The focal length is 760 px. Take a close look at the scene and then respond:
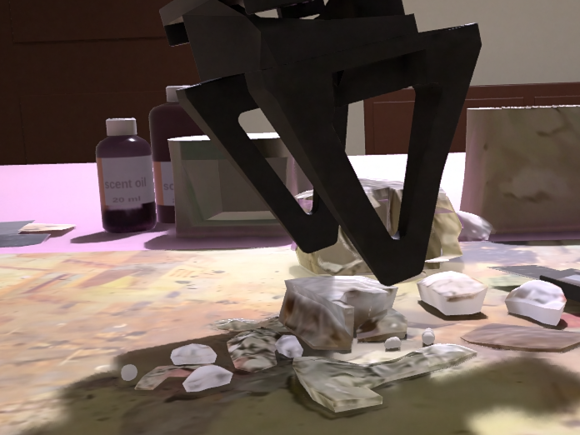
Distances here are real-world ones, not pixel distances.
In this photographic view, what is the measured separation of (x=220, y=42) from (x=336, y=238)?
10.2 centimetres

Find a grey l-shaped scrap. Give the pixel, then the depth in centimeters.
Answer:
[329, 388], 20.2 centimeters

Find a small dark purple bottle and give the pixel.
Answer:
[123, 167]

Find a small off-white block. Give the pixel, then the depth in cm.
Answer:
(457,285), 28.1 cm

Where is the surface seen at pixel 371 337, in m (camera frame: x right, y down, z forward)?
(0.027, 0.040, 0.252)

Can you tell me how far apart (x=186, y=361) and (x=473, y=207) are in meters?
0.271

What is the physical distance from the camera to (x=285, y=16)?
0.299 meters

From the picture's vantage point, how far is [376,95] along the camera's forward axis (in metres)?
0.216

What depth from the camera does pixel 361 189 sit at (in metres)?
0.221

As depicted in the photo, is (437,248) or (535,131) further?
(535,131)

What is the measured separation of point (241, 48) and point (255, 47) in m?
0.014

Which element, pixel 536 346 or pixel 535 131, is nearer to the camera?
pixel 536 346

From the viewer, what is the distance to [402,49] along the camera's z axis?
0.206m

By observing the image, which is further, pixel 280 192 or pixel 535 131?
pixel 535 131

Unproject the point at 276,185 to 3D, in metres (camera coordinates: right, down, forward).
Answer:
(-0.005, -0.012, 0.293)

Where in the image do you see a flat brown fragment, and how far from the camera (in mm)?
(500, 337), 242 mm

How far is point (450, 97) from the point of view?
22.0 cm

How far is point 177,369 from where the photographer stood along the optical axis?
0.231 m

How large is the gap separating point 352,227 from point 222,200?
1.080 ft

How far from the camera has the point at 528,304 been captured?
26.6 centimetres

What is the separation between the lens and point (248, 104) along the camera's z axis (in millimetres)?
287

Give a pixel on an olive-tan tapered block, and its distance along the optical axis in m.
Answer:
(512, 180), 0.437 m
